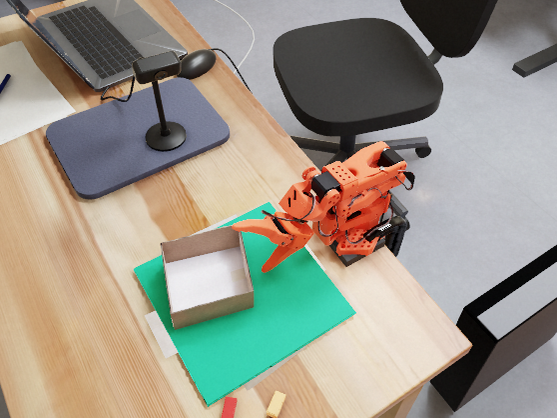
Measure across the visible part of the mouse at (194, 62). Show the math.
Real size ≈ 5.5 cm
Edge pixels: (189, 53), (201, 75)
Apparent size = √((201 - 189)² + (75 - 53)²) = 25 px
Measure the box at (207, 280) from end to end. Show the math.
Real size ≈ 13.0 cm
Edge pixels: (196, 234), (216, 317)
Apparent size = √((216 - 196)² + (317 - 234)²) = 85 px
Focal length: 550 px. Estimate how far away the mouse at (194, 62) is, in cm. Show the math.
Depth = focal length × real size / apparent size = 550 × 5.5 / 25 = 121.0 cm
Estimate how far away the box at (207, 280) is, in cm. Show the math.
Depth = focal length × real size / apparent size = 550 × 13.0 / 85 = 84.1 cm
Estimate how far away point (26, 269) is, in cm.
87.1
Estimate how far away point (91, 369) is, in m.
0.772
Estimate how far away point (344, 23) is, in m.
1.815
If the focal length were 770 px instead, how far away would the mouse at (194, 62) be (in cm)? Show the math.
Depth = focal length × real size / apparent size = 770 × 5.5 / 25 = 169.4 cm
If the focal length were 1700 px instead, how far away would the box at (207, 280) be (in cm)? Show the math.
Depth = focal length × real size / apparent size = 1700 × 13.0 / 85 = 260.0 cm
